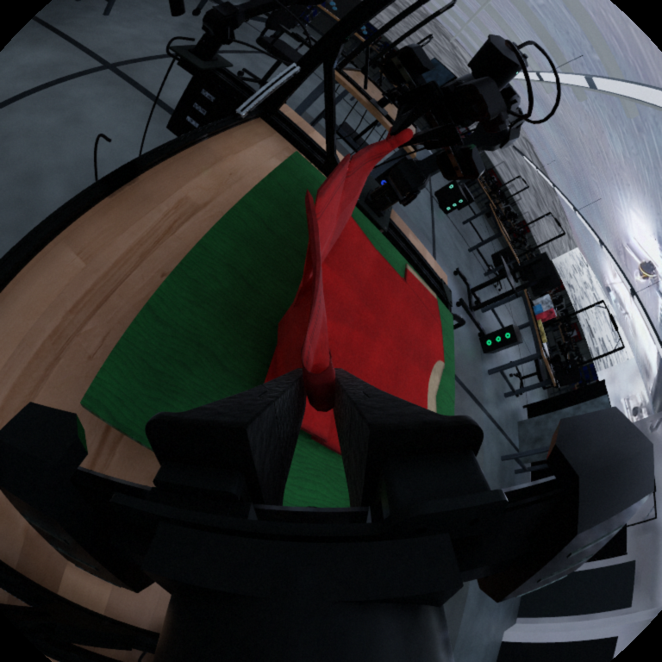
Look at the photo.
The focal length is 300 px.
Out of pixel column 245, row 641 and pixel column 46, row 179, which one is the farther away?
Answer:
pixel column 46, row 179
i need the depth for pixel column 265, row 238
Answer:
12 inches
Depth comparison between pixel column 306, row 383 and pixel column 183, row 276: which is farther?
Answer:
pixel column 183, row 276
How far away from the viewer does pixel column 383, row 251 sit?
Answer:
18 inches
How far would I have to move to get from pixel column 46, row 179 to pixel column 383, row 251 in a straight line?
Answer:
55 inches
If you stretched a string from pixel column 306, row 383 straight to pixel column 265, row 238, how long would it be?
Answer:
9 inches
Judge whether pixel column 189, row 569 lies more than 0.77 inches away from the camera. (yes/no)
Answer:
yes
